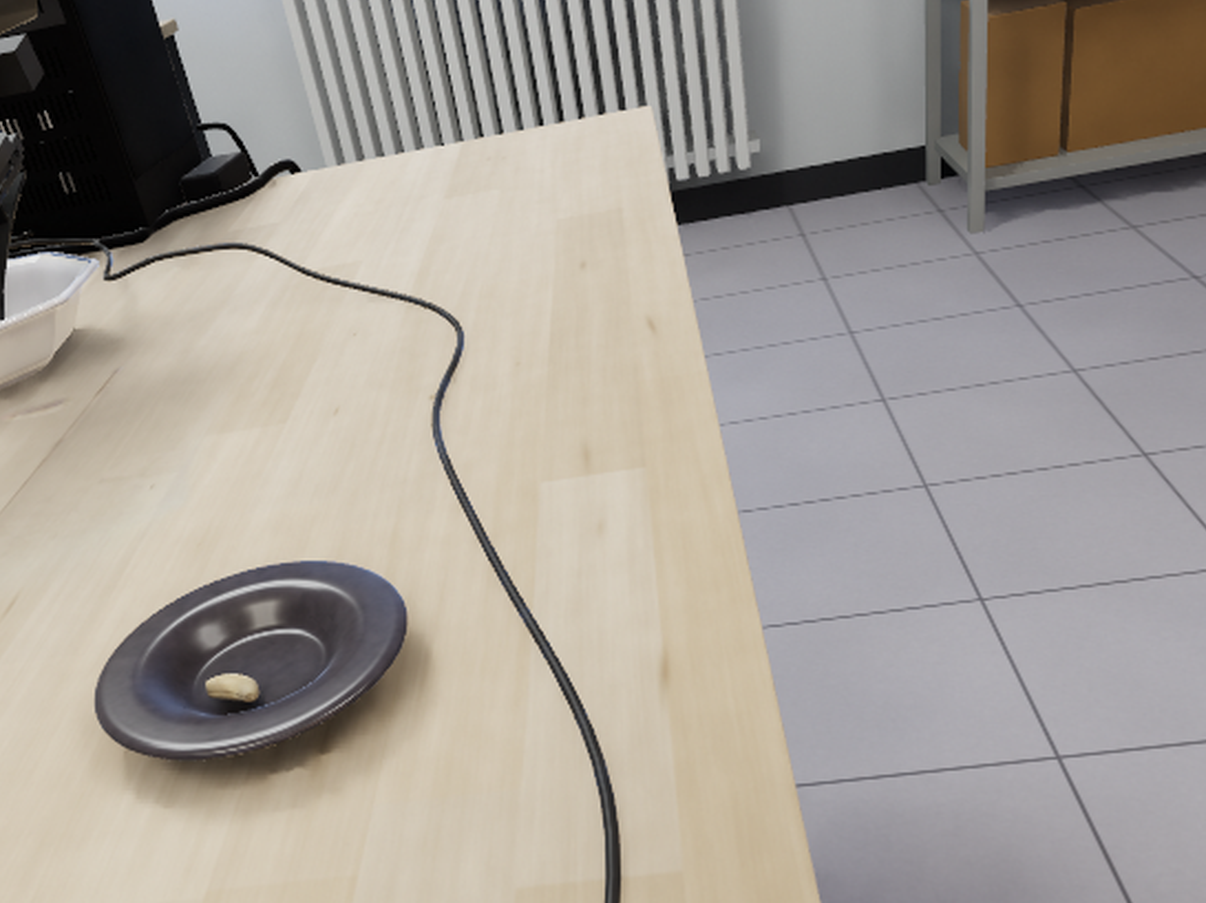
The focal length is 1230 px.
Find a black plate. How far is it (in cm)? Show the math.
Pixel: (303, 625)
Opposite edges: (95, 712), (406, 609)
Size in pixels = √((406 - 95)² + (712 - 609)²) = 328 px
True size ≈ 10.7 cm
Distance = focal length · true size / size in pixels = 1230 · 10.7 / 328 = 40.1 cm
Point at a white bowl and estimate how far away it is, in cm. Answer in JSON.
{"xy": [56, 288], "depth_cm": 80.7}
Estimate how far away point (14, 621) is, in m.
0.505
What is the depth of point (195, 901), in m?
0.346
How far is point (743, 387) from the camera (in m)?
2.317
